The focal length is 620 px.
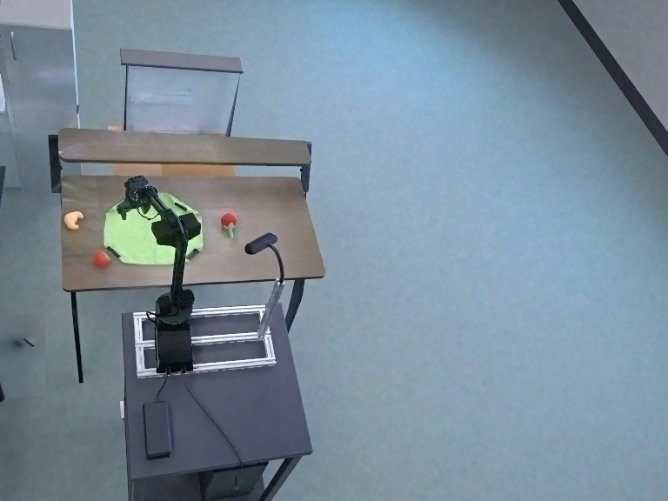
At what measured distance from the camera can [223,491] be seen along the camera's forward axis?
2.031m

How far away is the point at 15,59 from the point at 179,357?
4.386 feet

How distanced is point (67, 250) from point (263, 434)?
80.6cm

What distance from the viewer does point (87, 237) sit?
1.900 m

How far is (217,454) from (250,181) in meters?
0.986

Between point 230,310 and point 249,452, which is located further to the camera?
point 230,310

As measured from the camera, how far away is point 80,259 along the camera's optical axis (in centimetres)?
184.8

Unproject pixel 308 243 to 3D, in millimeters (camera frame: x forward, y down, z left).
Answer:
(2119, -22, 88)

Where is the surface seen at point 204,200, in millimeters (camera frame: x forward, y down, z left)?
(2107, -170, 438)

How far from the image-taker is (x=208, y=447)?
63.25 inches

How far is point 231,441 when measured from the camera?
1.632m

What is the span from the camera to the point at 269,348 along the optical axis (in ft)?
5.932

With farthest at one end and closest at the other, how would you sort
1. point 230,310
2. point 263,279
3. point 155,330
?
1. point 263,279
2. point 230,310
3. point 155,330

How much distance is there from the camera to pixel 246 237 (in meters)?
2.063

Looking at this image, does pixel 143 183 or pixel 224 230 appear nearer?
pixel 143 183

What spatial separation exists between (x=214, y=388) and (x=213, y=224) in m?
0.586

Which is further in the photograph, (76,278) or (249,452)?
(76,278)

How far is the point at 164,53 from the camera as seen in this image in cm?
212.5

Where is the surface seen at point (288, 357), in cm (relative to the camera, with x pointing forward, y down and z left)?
(182.2, 31.3, 13.4)

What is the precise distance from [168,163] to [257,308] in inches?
22.14

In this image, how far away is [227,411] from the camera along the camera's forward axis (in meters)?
1.676

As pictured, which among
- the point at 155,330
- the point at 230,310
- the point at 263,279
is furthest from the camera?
the point at 263,279

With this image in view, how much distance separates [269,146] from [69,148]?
64.2 centimetres
